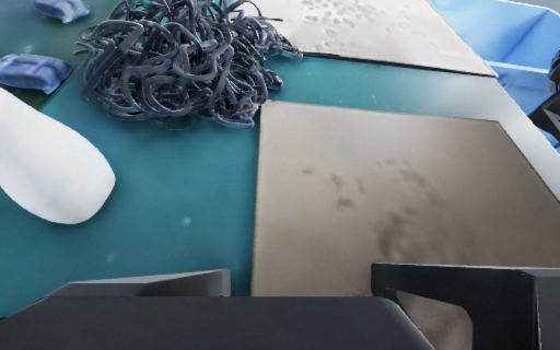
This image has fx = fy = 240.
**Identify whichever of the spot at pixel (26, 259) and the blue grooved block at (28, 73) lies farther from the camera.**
the blue grooved block at (28, 73)

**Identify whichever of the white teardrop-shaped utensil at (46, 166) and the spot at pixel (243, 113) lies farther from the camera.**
the spot at pixel (243, 113)

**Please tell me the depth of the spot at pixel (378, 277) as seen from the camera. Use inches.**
approximately 4 in

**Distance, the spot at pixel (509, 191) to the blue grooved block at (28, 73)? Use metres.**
approximately 0.38 m

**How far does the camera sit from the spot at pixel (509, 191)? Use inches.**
approximately 7 in

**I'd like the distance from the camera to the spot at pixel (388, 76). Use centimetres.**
approximately 26 cm

